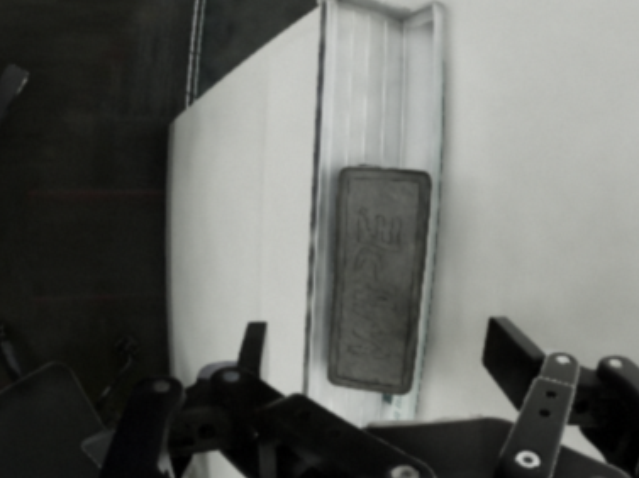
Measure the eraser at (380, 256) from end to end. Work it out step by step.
True size ≈ 12.4 cm
Edges: (373, 391), (386, 167)
Apparent size = √((386 - 373)² + (391 - 167)²) = 224 px
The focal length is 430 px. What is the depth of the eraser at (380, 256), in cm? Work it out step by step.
Depth = focal length · true size / apparent size = 430 · 12.4 / 224 = 23.8 cm
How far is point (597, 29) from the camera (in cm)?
14.5
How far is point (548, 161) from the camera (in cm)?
17.9
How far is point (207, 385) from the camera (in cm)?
11.4
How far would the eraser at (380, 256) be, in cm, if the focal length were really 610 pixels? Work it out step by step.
Depth = focal length · true size / apparent size = 610 · 12.4 / 224 = 33.8 cm
